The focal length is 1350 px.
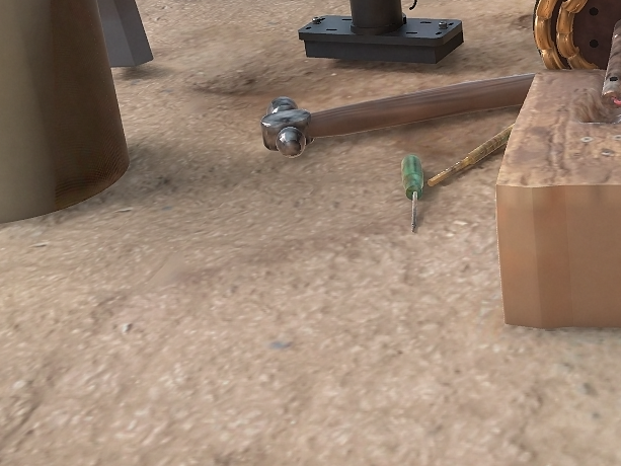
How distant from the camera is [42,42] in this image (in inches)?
52.57

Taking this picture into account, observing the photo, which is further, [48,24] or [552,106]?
[48,24]

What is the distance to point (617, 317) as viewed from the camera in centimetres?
101.7

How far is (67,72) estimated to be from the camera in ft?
4.471

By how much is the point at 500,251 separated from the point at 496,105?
0.466 meters

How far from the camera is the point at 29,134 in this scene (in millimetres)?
1352

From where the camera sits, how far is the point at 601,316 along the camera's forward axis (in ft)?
3.348

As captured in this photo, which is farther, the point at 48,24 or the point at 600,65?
the point at 48,24

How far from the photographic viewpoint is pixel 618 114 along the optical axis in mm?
1134

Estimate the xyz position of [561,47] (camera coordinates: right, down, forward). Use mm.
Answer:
(224, -166, 1195)

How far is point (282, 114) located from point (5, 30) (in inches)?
12.07

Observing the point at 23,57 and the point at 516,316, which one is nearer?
the point at 516,316

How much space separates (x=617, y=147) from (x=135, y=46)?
86.4cm

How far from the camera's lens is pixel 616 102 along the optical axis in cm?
109.4

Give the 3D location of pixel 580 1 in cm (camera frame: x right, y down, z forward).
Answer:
(23.5, -20.1, 116.1)

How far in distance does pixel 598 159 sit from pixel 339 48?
683mm

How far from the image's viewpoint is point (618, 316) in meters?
1.016
